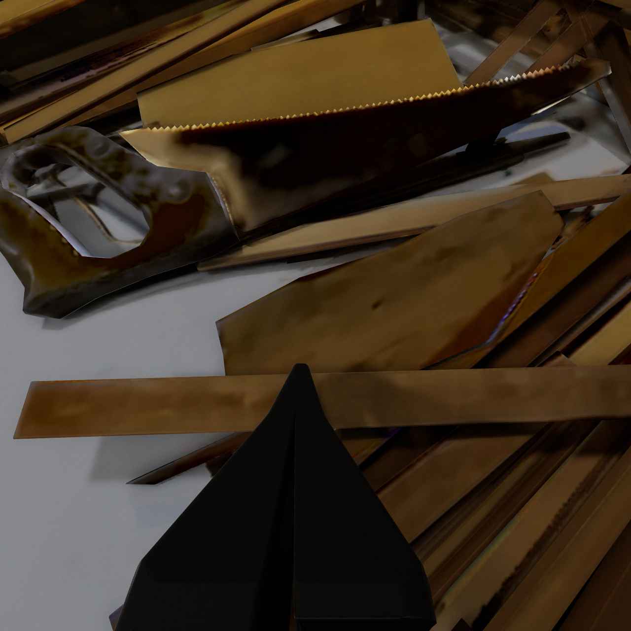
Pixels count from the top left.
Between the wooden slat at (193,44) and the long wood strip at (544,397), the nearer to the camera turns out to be the long wood strip.
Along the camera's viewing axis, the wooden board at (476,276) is 16.1 cm out.
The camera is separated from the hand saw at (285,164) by 20.2 cm.
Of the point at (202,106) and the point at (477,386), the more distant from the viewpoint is the point at (202,106).
